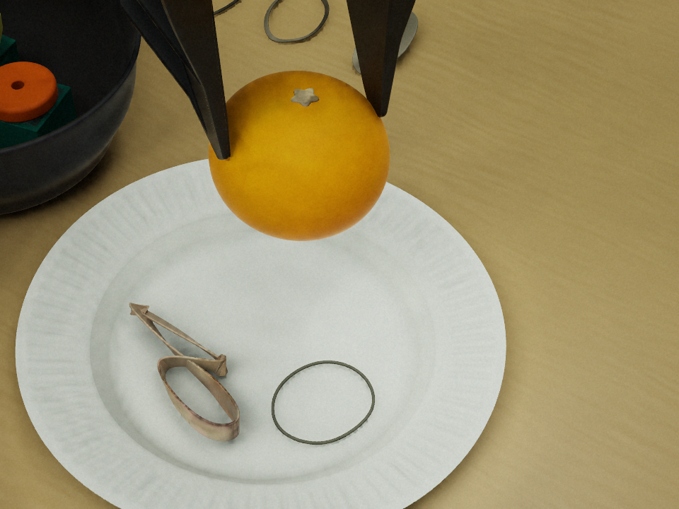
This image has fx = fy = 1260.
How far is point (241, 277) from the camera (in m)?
0.633
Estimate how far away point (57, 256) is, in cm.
61.2
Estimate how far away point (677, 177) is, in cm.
69.5
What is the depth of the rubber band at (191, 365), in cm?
58.8
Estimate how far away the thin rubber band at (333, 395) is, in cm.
61.2
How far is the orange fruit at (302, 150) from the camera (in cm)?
53.1
